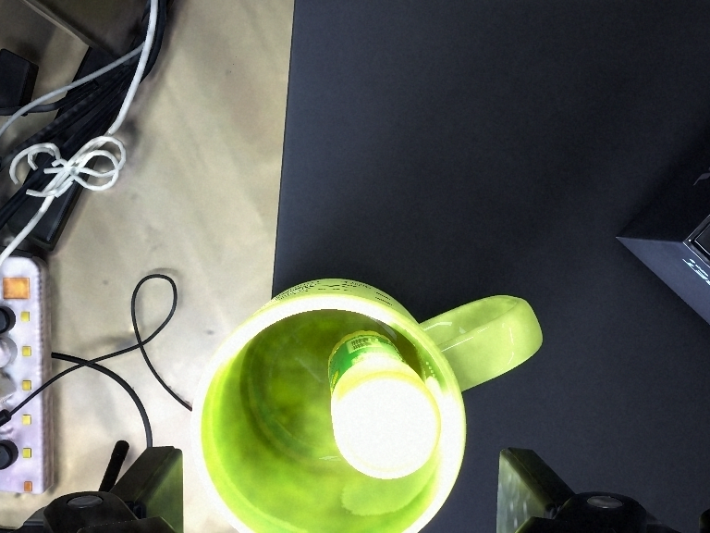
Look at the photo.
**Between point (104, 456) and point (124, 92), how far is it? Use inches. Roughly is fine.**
roughly 18 inches

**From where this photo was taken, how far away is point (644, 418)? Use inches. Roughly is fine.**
roughly 15 inches

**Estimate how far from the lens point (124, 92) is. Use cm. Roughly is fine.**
roughly 104 centimetres

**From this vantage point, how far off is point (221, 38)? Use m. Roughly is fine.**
roughly 1.09 metres

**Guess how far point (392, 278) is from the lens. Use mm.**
roughly 368 millimetres

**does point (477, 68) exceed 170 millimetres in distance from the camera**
yes

